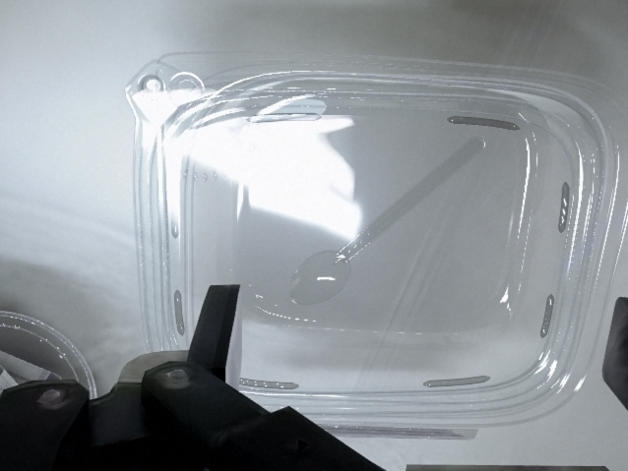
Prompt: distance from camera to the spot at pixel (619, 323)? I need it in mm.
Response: 153 mm

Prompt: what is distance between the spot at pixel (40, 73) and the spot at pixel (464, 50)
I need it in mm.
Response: 188 mm

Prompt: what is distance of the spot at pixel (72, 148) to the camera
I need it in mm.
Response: 318 mm

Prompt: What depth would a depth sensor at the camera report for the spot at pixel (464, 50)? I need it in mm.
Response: 307 mm

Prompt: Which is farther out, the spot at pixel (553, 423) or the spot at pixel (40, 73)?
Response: The spot at pixel (553, 423)

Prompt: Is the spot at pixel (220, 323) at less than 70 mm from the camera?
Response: No

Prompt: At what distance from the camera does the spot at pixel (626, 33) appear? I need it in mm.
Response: 306 mm

